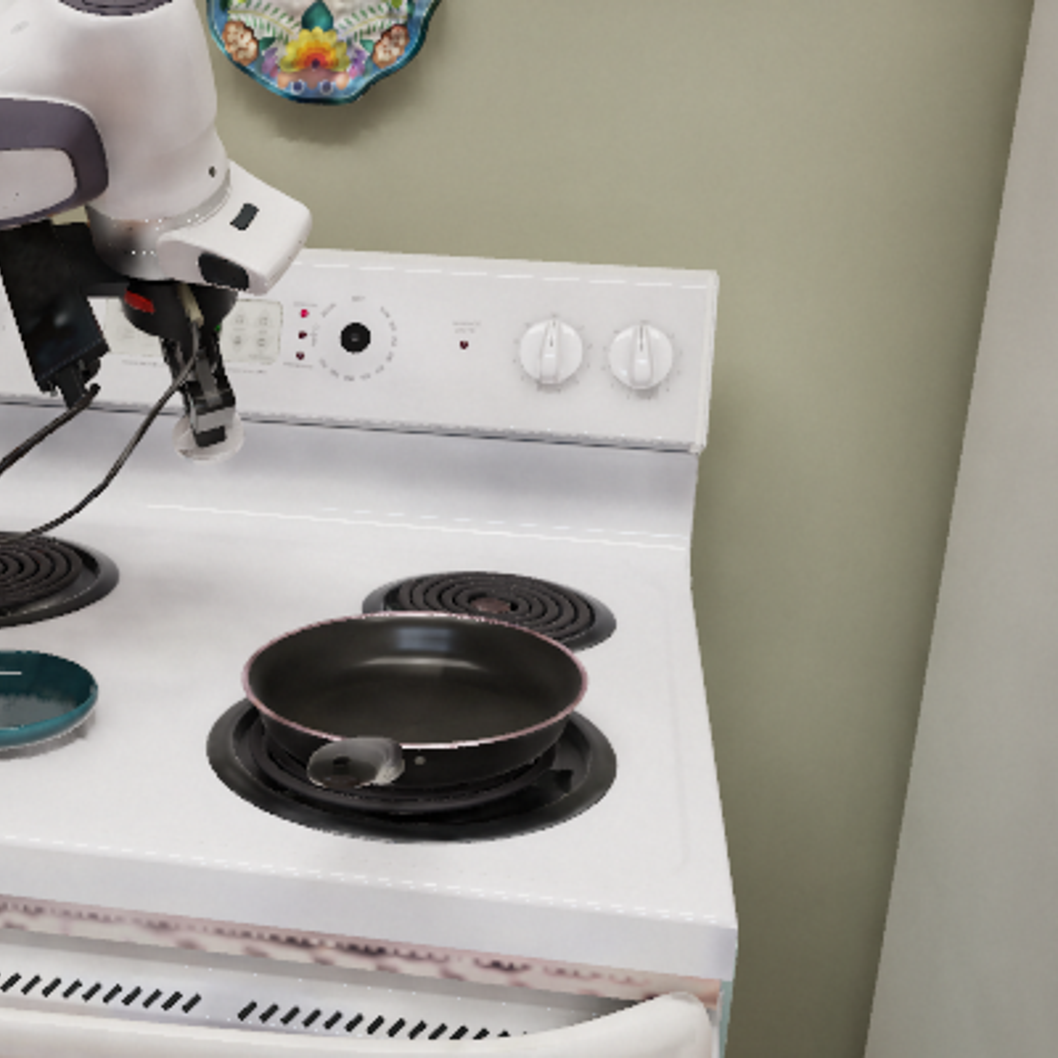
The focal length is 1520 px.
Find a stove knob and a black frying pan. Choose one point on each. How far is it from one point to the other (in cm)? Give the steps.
Stove knob: pixel (559, 355), depth ≈ 120.9 cm
Black frying pan: pixel (437, 696), depth ≈ 96.2 cm
Offset across the image ≈ 26.7 cm
Depth offset = 120.9 - 96.2 = 24.7 cm
Distance = sqrt(offset across the image^2 + depth offset^2) = sqrt(26.7^2 + 24.7^2) = 36.4 cm
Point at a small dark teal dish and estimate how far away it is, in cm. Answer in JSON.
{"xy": [17, 704], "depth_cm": 94.8}
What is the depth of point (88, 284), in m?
0.891
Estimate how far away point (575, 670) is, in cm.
91.9
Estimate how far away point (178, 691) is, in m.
0.989
